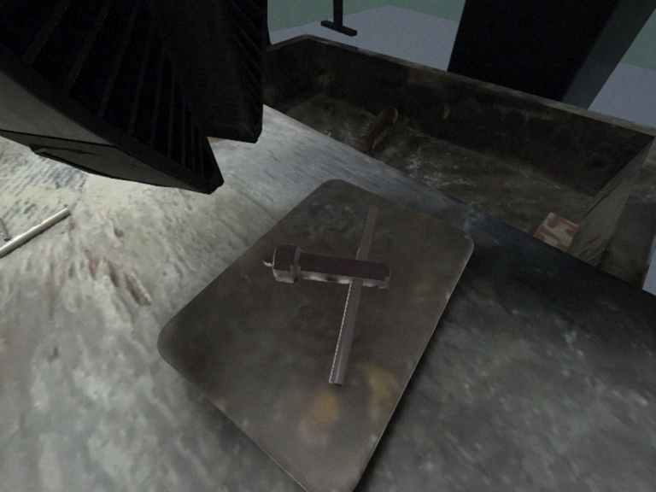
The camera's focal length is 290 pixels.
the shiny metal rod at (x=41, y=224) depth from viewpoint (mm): 130
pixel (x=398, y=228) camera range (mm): 98
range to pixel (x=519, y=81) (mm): 326
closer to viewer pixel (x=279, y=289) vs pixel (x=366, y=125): pixel (x=279, y=289)
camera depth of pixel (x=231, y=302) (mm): 82
